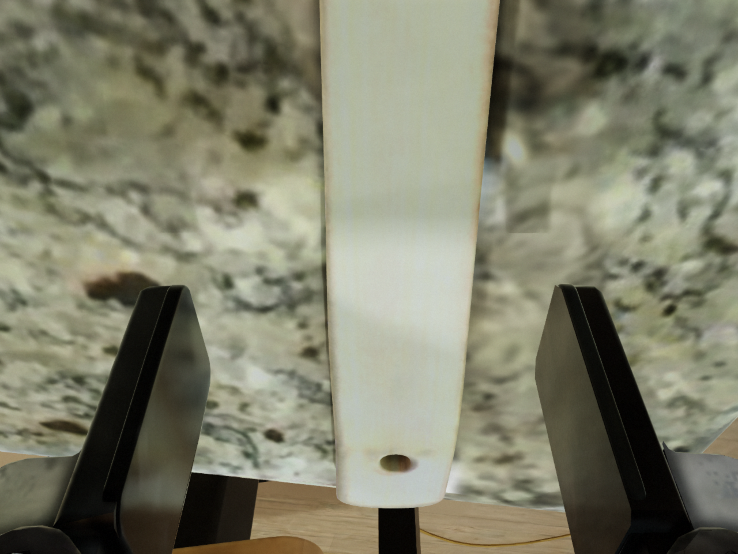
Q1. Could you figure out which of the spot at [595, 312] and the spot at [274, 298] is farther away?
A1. The spot at [274, 298].

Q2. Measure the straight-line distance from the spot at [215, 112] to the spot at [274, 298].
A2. About 4.0 cm.

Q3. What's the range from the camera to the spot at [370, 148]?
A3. About 9.4 cm.

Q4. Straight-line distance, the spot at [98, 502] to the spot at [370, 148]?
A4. About 5.7 cm.

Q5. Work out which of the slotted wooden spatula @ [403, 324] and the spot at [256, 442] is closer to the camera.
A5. The slotted wooden spatula @ [403, 324].

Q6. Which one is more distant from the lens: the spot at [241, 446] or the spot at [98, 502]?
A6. The spot at [241, 446].

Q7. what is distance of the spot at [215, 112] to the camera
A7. About 9.9 cm.

